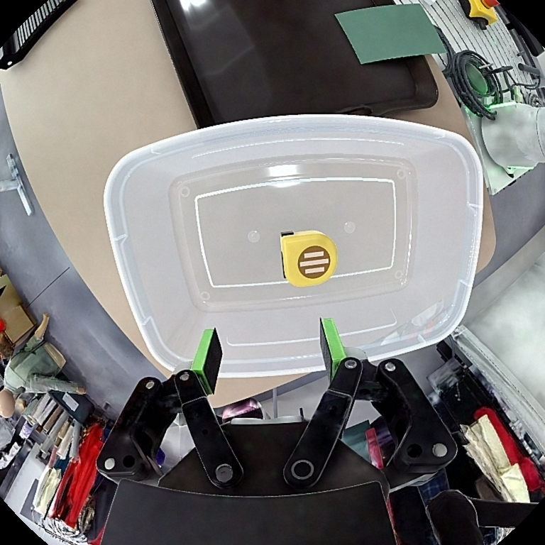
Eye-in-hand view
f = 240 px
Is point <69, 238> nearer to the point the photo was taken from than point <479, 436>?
yes
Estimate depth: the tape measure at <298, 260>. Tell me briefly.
Close to 0.247 m.
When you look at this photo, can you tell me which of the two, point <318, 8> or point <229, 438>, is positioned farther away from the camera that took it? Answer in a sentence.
The more distant is point <318, 8>.
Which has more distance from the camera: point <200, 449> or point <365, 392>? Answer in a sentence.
My answer is point <365, 392>.
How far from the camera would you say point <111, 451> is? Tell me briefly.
0.065 m.
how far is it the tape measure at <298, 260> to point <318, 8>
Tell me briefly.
Best guess: 0.318 m.
